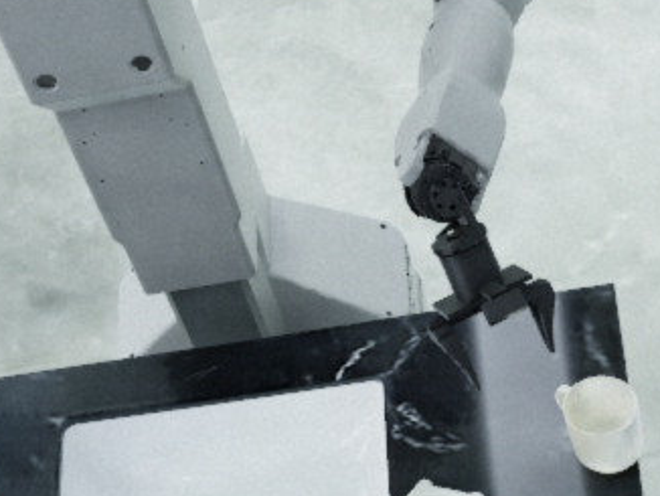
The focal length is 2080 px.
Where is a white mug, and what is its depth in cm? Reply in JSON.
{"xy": [602, 448], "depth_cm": 238.4}
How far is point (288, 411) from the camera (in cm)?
268.0
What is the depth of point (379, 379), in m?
2.607
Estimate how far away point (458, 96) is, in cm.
227.0
